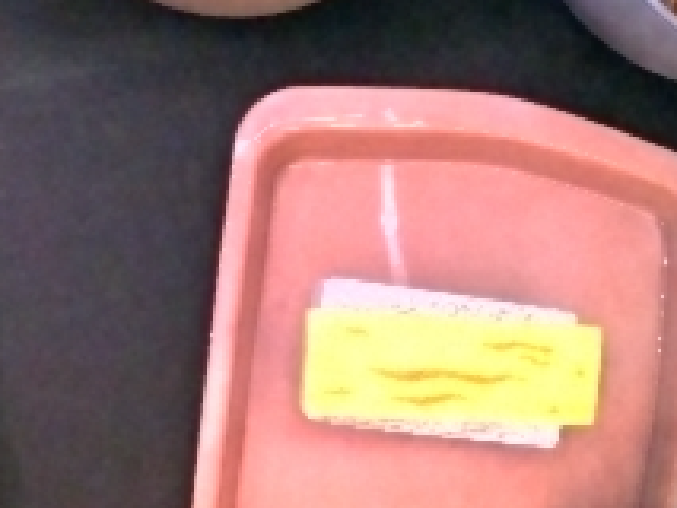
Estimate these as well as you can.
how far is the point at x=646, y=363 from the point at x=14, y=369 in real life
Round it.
0.19 m.
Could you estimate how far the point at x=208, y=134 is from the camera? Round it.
0.20 m.
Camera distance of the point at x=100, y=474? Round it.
0.19 m.
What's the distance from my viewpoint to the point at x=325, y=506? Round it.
0.20 m.
